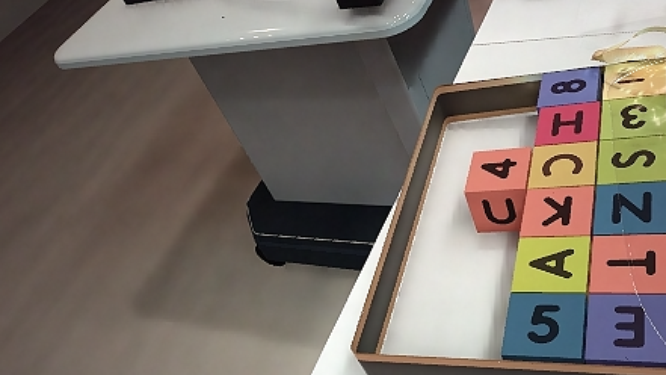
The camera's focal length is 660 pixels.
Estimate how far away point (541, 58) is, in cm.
71.2
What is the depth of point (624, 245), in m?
0.446
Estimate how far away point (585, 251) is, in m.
0.454
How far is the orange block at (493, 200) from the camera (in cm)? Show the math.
True size ~ 7.0 cm
Edge pixels: (489, 232), (502, 149)
Size in the image = sqrt((502 - 489)**2 + (232 - 149)**2) = 84 px
Distance = focal length * true size / size in the image = 660 * 7.0 / 84 = 55.0 cm
